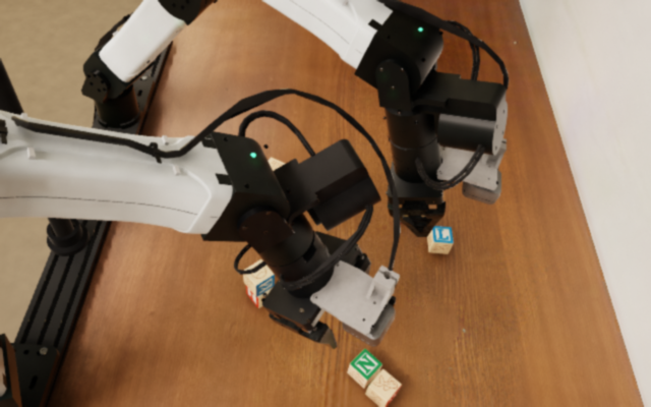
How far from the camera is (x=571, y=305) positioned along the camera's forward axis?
814 mm

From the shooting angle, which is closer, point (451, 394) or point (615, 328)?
point (451, 394)

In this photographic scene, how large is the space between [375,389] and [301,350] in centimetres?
11.2

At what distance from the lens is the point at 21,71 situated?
208.5 centimetres

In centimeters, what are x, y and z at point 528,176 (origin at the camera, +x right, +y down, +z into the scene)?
(34.5, -4.6, 96.1)

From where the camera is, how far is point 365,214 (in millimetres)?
512

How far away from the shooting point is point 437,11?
1.24 metres

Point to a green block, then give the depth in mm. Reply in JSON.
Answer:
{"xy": [357, 369], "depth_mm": 698}

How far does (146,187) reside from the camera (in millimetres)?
382

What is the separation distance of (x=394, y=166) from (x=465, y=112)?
0.13 meters

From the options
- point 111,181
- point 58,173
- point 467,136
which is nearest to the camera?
point 58,173

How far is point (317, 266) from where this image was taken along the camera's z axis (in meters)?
0.54

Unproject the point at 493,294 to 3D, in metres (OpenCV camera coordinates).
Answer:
(0.242, 0.131, 0.815)

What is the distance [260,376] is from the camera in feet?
2.34

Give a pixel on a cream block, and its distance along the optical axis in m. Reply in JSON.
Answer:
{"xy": [385, 381], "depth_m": 0.692}

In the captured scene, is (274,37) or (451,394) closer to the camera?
(451,394)

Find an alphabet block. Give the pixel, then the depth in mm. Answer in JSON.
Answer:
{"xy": [437, 234], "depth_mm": 834}

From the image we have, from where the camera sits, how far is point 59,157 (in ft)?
1.13

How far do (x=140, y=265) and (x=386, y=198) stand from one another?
385 millimetres

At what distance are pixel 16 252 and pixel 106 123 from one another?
0.96m
